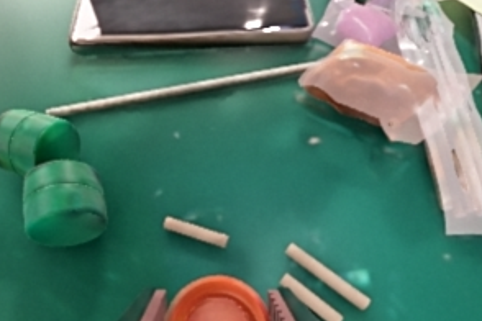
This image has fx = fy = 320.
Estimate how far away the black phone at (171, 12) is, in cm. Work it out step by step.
Real size: about 16.6 cm
Endpoints: (72, 18), (311, 5)
Apparent size = sqrt((311 - 72)^2 + (18 - 5)^2) = 239 px
Depth = focal length * real size / apparent size = 320 * 16.6 / 239 = 22.2 cm
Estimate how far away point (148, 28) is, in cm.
21.4
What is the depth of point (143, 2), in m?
0.23
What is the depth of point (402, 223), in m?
0.15
